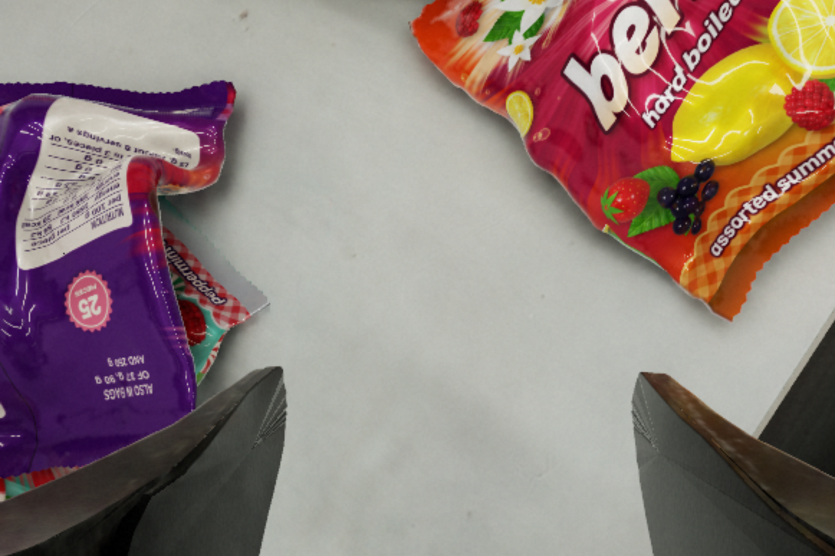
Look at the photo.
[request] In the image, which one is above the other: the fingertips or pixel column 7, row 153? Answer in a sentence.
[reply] Pixel column 7, row 153 appears above the fingertips in the image.
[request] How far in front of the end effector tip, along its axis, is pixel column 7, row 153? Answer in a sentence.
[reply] Only counting the approach direction, pixel column 7, row 153 is forward of the fingertip plane by 126 millimetres.
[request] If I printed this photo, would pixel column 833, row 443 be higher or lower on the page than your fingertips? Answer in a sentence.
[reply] Pixel column 833, row 443 is lower in the photo.
